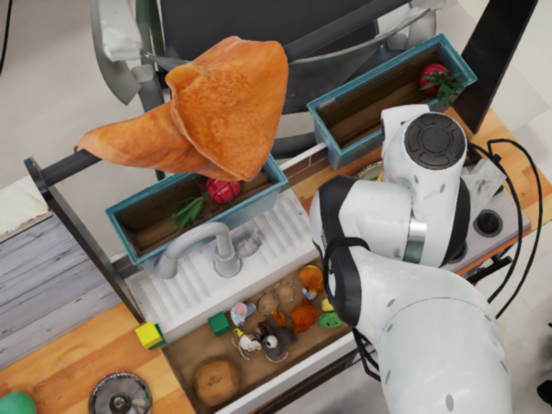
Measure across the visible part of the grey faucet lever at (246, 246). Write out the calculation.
Physical size ≈ 5.0 cm
Edges: (235, 256), (259, 235)
Size in the image = √((259 − 235)² + (256 − 235)²) = 32 px
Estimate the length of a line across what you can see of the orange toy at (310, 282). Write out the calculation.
Physical size ≈ 5.8 cm
Edges: (309, 265), (312, 298)
Size in the image = √((312 − 309)² + (298 − 265)²) = 33 px
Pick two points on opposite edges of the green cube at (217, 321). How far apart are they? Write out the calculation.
Physical size ≈ 3.7 cm
Edges: (214, 314), (223, 333)
Size in the image = √((223 − 214)² + (333 − 314)²) = 21 px
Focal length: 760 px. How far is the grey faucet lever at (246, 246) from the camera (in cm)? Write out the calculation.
Distance = focal length × physical size / size in the image = 760 × 5.0 / 32 = 118.8 cm
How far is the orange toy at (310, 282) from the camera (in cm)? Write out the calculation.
Distance = focal length × physical size / size in the image = 760 × 5.8 / 33 = 133.6 cm
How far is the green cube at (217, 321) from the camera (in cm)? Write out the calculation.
Distance = focal length × physical size / size in the image = 760 × 3.7 / 21 = 133.9 cm
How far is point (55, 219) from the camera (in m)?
0.88
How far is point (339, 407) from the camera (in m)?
1.74
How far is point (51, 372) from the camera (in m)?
1.20
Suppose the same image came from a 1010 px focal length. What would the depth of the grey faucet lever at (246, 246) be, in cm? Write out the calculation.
Distance = focal length × physical size / size in the image = 1010 × 5.0 / 32 = 157.8 cm
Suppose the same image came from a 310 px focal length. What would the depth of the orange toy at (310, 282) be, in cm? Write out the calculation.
Distance = focal length × physical size / size in the image = 310 × 5.8 / 33 = 54.5 cm
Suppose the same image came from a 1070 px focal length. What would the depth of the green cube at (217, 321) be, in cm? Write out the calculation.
Distance = focal length × physical size / size in the image = 1070 × 3.7 / 21 = 188.5 cm
